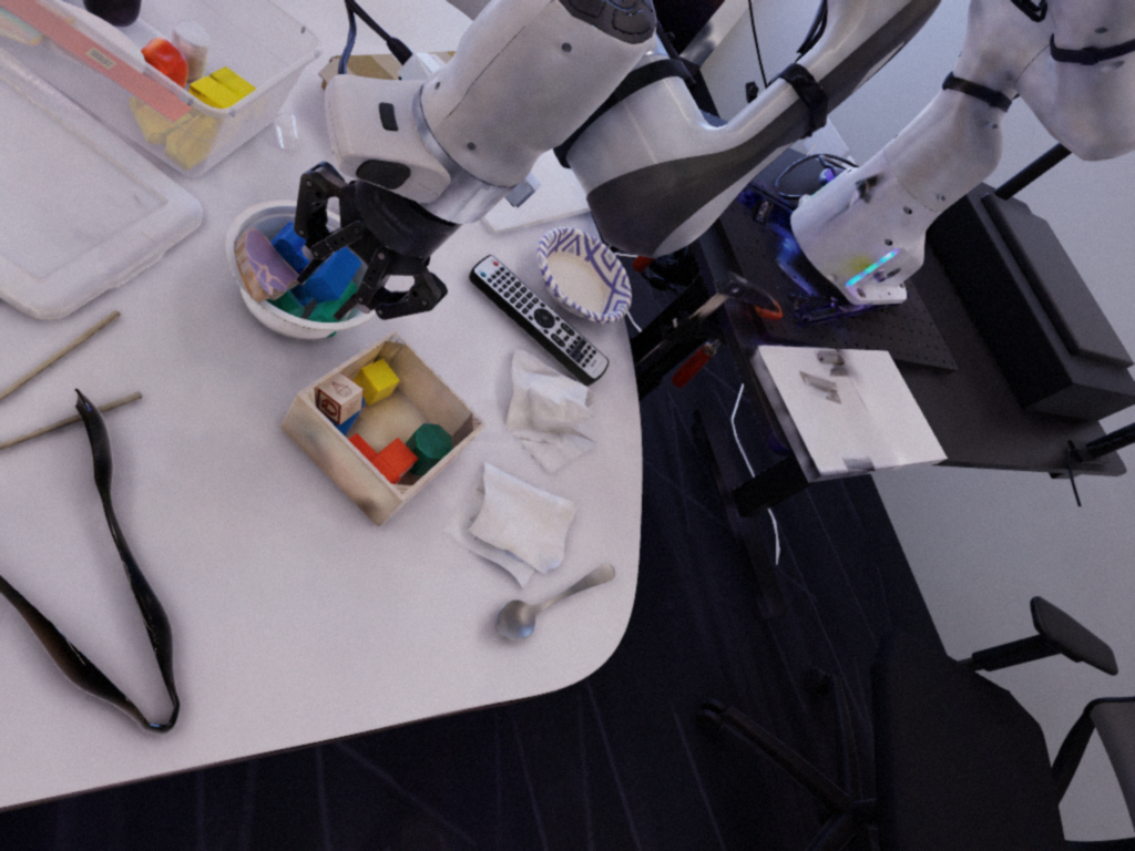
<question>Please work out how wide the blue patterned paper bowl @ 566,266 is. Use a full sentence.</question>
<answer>In reality, the blue patterned paper bowl @ 566,266 is 15 centimetres wide.</answer>
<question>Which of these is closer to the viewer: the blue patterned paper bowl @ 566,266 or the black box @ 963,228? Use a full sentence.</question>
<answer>In the depth comparison of the blue patterned paper bowl @ 566,266 and the black box @ 963,228, the closer one is the blue patterned paper bowl.</answer>
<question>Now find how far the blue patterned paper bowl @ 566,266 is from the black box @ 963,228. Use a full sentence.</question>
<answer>The vector from the black box @ 963,228 to the blue patterned paper bowl @ 566,266 has a length of 83 centimetres.</answer>
